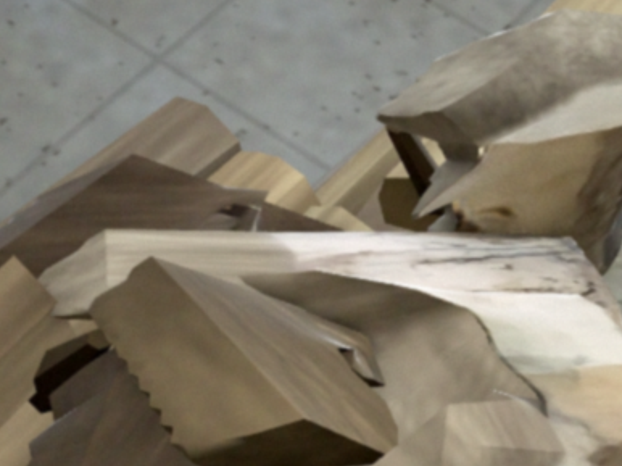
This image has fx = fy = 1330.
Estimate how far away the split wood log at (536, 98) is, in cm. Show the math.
Actual size ~ 23.4 cm
Edges: (501, 233), (560, 9)
Size in the image = sqrt((560 - 501)**2 + (233 - 9)**2) = 232 px
Depth = focal length * actual size / size in the image = 1330 * 23.4 / 232 = 134.1 cm
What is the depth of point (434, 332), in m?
1.150
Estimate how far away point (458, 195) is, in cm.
134.3
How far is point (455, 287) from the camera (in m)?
1.264
